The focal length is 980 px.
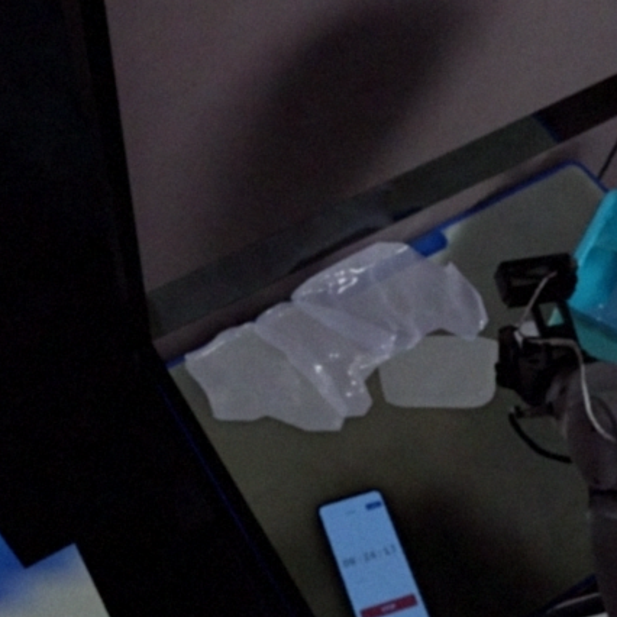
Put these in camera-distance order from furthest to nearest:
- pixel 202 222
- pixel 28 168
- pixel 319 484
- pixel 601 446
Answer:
pixel 319 484 → pixel 202 222 → pixel 28 168 → pixel 601 446

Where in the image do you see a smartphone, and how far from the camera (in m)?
(348,538), 1.082 m

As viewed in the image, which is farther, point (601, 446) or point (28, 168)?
point (28, 168)

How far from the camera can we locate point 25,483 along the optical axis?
1.482m

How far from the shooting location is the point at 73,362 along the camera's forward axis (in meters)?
1.258

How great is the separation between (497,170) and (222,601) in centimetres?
96.5

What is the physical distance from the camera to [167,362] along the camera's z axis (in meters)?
1.194

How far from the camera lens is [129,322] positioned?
1.061m

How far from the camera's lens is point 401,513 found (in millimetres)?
1111

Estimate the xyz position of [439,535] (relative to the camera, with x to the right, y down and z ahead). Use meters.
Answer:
(0.140, 0.246, 1.102)

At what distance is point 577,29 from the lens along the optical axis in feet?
3.554

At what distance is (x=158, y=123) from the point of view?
812mm

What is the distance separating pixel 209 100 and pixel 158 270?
237 mm

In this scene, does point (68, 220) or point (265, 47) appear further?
point (68, 220)

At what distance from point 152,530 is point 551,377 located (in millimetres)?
1123

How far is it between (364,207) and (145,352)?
32.1cm

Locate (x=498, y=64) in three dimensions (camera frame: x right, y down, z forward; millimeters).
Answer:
(198, -259, 1050)

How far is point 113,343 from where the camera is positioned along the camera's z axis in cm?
127.7
